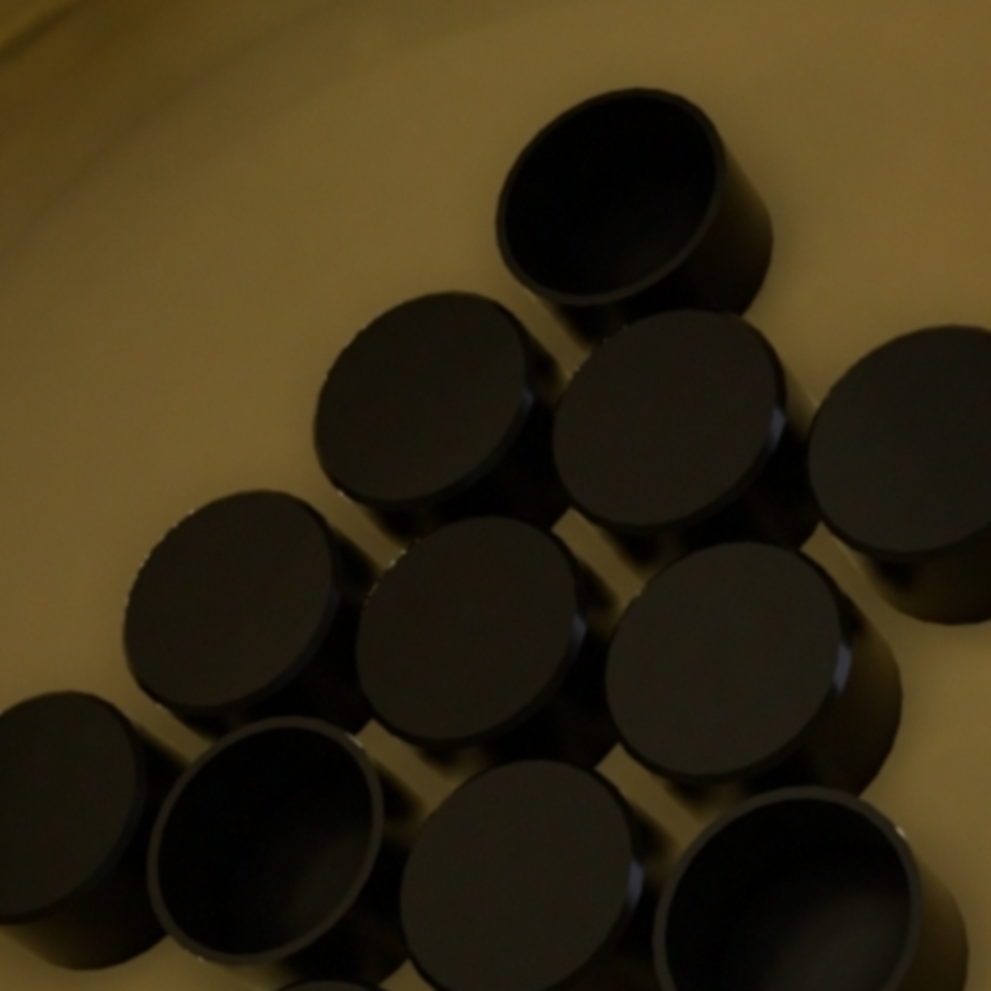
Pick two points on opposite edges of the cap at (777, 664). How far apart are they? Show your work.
Actual size ≈ 3.5 cm
Opposite edges: (658, 784), (847, 595)
Size in the image = √((847 - 658)² + (784 - 595)²) = 267 px
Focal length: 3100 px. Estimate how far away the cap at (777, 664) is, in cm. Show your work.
Distance from the camera = focal length × actual size / size in the image = 3100 × 3.5 / 267 = 40.6 cm
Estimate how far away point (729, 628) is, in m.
0.40
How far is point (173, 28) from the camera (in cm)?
49.6
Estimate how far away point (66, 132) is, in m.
0.50
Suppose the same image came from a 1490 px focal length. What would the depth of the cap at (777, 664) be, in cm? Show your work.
Distance from the camera = focal length × actual size / size in the image = 1490 × 3.5 / 267 = 19.5 cm
